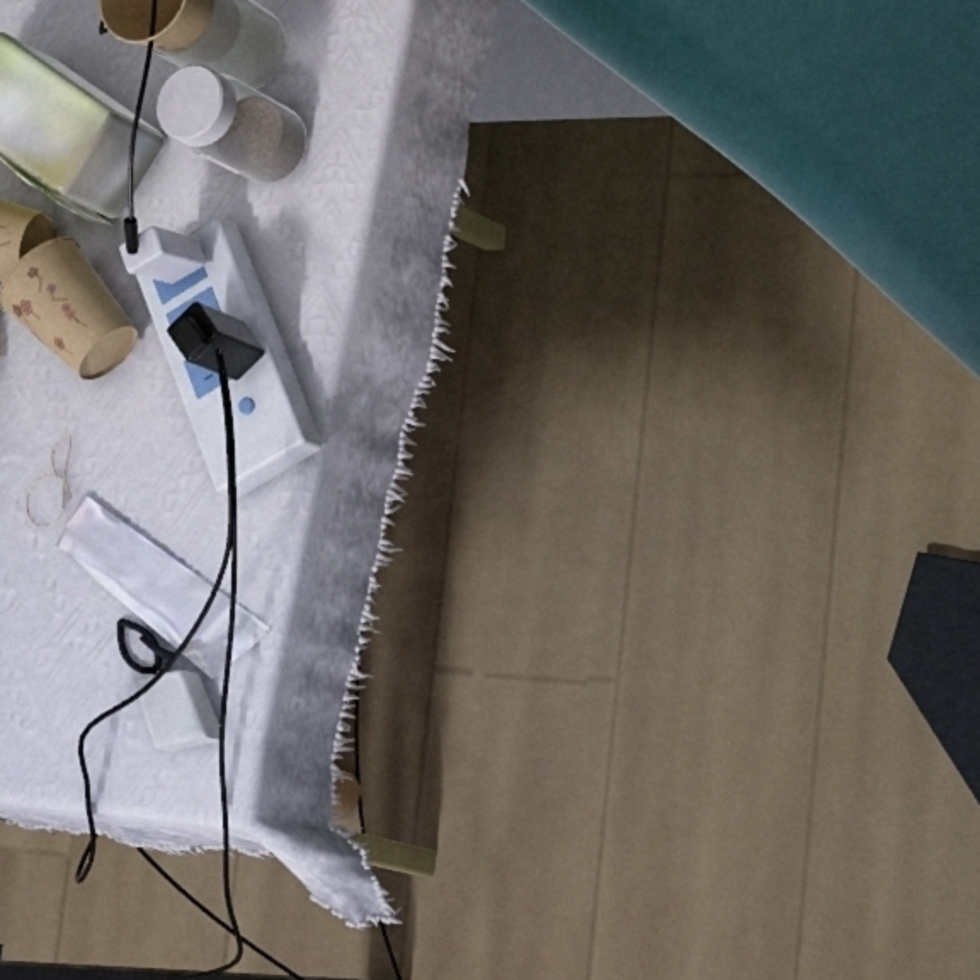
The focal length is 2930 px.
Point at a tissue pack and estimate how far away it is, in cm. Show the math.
Position in the image: (17, 113)
Opposite edges: (20, 176), (86, 81)
Apparent size = √((86 - 20)² + (176 - 81)²) = 116 px
True size ≈ 8.3 cm
Distance from the camera = focal length · true size / apparent size = 2930 · 8.3 / 116 = 209.6 cm
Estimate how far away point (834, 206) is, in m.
1.423
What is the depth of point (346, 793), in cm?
270.3
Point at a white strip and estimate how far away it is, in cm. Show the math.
Position in the image: (91, 526)
Opposite edges: (113, 595), (151, 542)
Apparent size = √((151 - 113)² + (595 - 542)²) = 65 px
True size ≈ 4.6 cm
Distance from the camera = focal length · true size / apparent size = 2930 · 4.6 / 65 = 207.4 cm
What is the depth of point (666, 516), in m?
2.638
